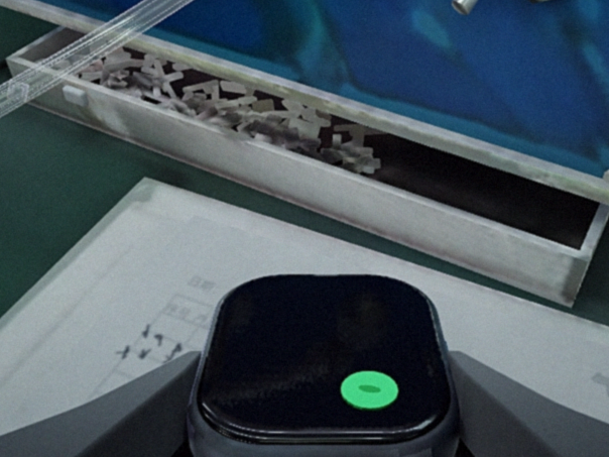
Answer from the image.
What's the as-the-crow-flies distance from the clear tube at (146, 8) to the watch at (315, 421)? Report lengths in centimetres. Answer in JSON. Answer: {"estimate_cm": 7.4}
Distance of the clear tube at (146, 8) from the lens? Report lengths in centimetres. Answer in JSON. Answer: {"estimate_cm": 11.9}
I want the one farther from the camera, the surface at (108, 215) or the watch at (315, 421). Answer in JSON. Answer: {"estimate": "surface at (108, 215)"}
please estimate depth for the surface at (578, 84)
Report lengths in centimetres. Answer in JSON. Answer: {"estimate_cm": 14.9}
What distance separates the surface at (469, 326) from the camera? Report lengths in centimetres. Answer in JSON. Answer: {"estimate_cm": 17.4}
What is the distance between the camera and the surface at (56, 403)? Report lengths in centimetres. Answer in JSON. Answer: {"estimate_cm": 16.4}
What's the depth to the surface at (272, 148)? Report lengths in centimetres. Answer in JSON. Answer: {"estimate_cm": 20.6}
